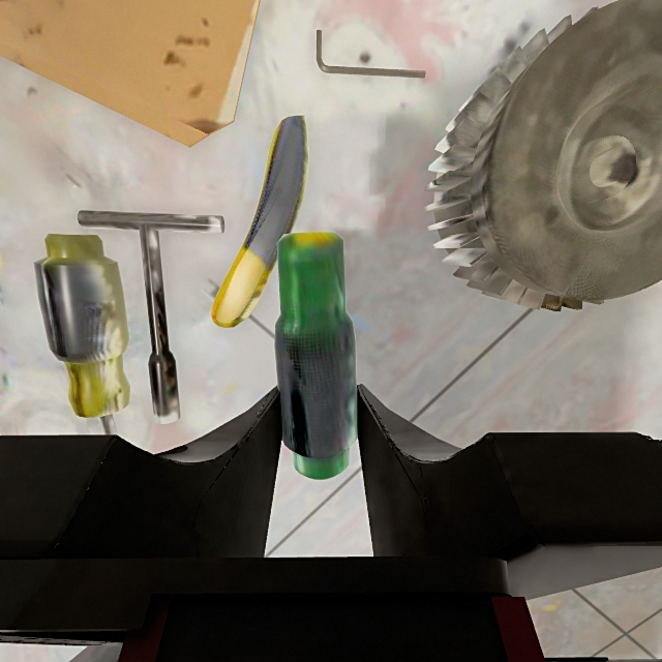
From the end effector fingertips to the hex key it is 6.6 inches.
